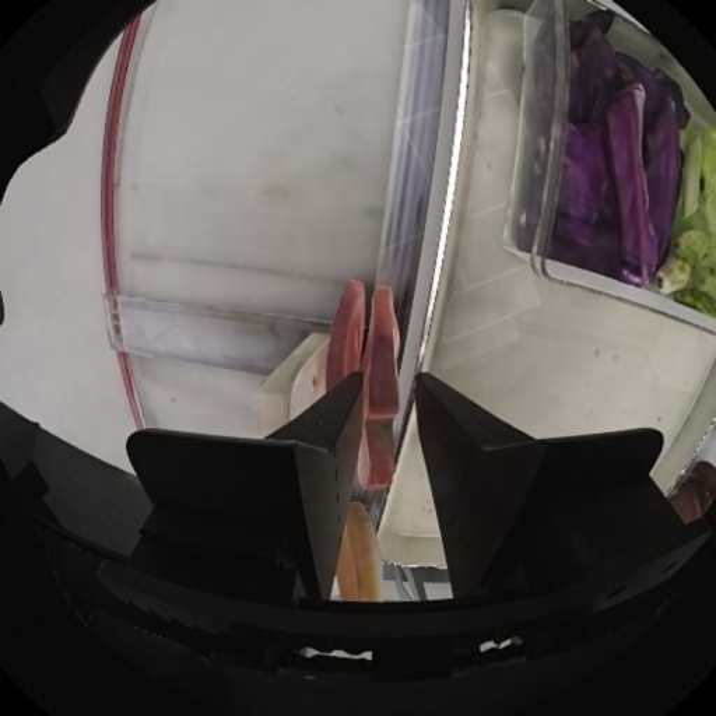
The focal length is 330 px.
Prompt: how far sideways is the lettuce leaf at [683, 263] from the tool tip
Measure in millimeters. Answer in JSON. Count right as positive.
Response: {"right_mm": 153}

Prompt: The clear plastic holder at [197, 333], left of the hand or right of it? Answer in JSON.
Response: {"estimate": "left"}

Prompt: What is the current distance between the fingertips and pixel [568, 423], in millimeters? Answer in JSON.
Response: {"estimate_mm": 139}

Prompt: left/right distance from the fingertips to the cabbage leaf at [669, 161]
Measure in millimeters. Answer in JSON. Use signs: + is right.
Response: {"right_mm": 131}

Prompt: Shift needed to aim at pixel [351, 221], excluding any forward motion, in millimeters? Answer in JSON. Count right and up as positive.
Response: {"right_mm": -16, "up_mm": 54}

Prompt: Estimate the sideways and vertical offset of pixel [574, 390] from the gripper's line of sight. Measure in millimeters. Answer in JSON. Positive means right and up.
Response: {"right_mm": 115, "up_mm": -30}

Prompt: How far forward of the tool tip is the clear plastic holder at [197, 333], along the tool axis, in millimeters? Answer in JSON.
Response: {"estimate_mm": 51}

